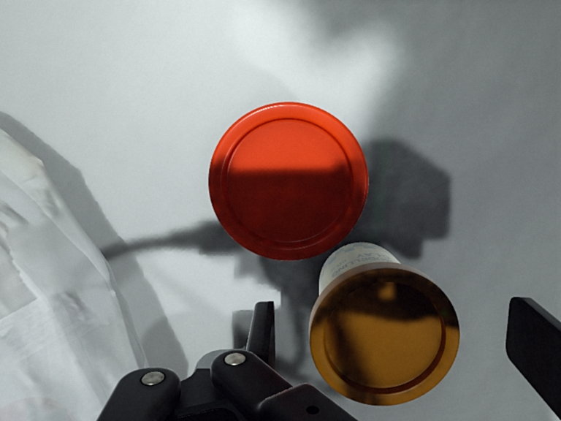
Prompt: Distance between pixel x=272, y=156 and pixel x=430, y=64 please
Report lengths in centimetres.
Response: About 8.8 centimeters.

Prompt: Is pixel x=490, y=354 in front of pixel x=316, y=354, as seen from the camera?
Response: nope

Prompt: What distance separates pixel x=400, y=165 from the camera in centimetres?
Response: The depth is 19.9 centimeters.

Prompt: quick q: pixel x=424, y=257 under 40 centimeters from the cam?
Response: yep

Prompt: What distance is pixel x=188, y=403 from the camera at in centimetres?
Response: Pixel x=188, y=403 sits about 10.5 centimeters away.

